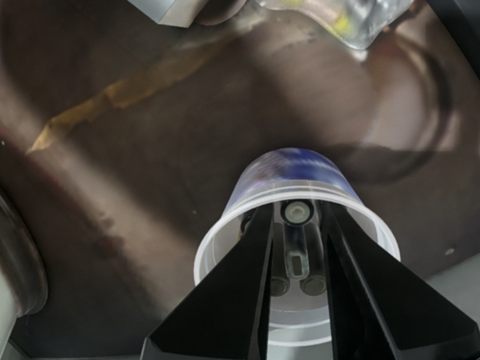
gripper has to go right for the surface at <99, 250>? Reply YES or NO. NO.
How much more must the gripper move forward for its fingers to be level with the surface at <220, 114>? 61 millimeters.
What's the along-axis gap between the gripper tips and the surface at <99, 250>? 33 millimeters.
